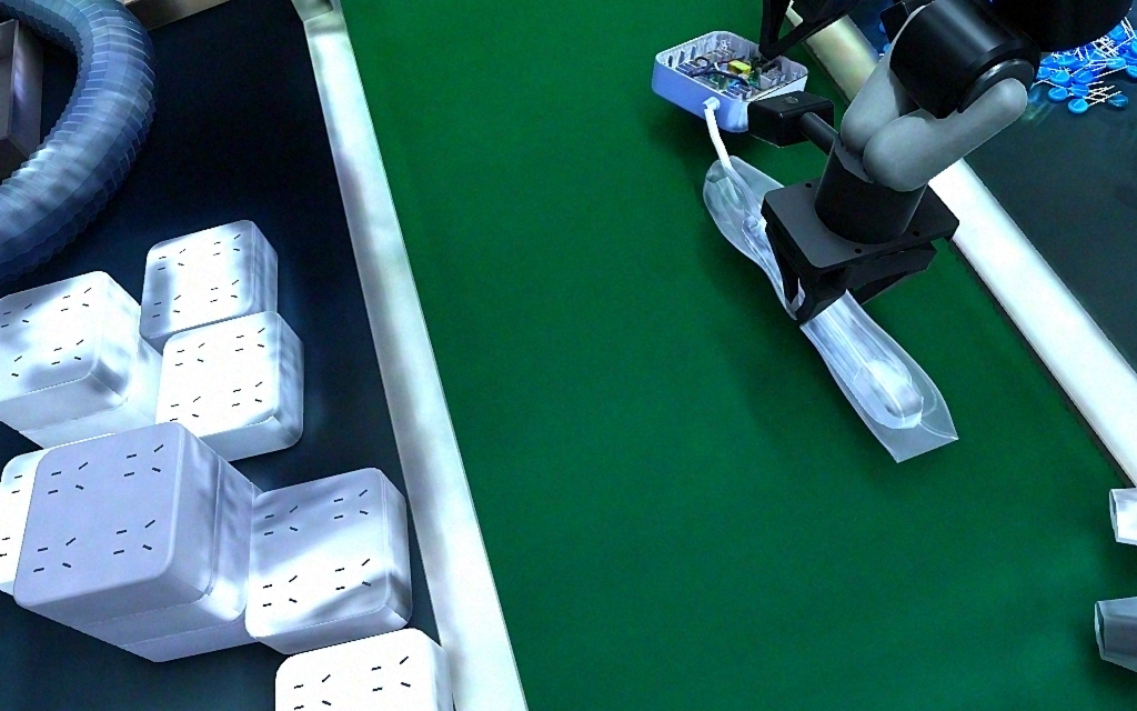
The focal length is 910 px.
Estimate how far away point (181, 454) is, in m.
0.531
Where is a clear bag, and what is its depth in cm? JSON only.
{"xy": [901, 381], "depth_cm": 56.3}
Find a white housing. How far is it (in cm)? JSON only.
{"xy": [52, 377], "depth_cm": 64.1}
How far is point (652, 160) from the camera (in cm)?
76.8
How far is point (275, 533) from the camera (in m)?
0.592
